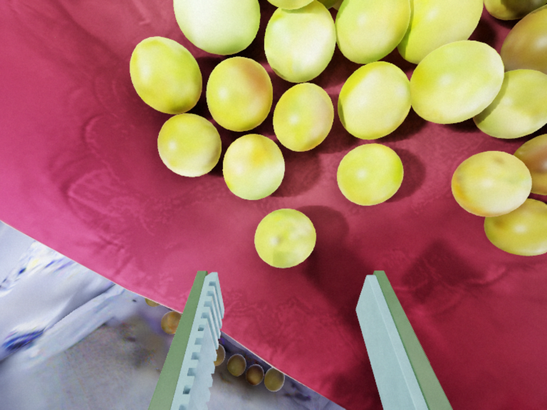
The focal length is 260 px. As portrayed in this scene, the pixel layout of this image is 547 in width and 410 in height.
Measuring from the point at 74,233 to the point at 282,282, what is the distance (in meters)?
0.111

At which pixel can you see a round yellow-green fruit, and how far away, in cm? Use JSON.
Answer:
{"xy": [284, 238], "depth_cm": 12.4}

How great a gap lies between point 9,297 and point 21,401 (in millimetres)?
120

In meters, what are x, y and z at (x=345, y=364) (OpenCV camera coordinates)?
(0.037, 0.083, 0.135)

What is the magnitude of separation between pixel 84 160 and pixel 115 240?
0.137ft

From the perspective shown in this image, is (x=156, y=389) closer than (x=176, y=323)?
Yes

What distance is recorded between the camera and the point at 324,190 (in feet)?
0.517

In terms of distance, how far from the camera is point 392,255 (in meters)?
0.150

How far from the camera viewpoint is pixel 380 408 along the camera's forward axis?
128mm

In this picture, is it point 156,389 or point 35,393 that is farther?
point 35,393

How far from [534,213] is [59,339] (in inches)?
17.49

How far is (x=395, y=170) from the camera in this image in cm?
12.6

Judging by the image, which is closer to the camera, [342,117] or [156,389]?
[156,389]

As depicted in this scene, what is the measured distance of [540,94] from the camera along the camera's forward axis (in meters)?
0.116

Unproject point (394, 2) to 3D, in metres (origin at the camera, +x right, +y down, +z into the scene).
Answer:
(0.051, -0.086, 0.111)

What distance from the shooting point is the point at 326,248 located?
0.514 feet

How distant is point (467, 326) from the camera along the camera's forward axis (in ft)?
0.405

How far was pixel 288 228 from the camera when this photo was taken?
0.411 feet
